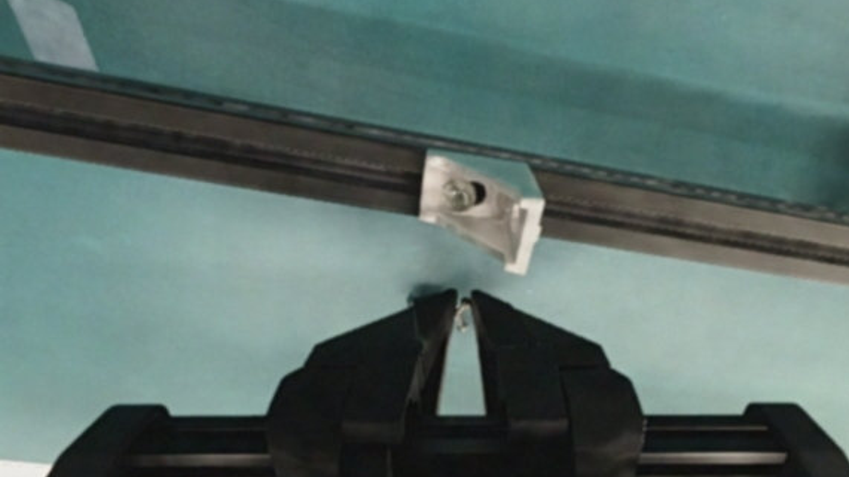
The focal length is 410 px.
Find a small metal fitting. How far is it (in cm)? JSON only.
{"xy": [504, 238], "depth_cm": 10.5}
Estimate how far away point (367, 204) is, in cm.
11.4
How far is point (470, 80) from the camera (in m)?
0.135
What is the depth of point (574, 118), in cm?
14.1
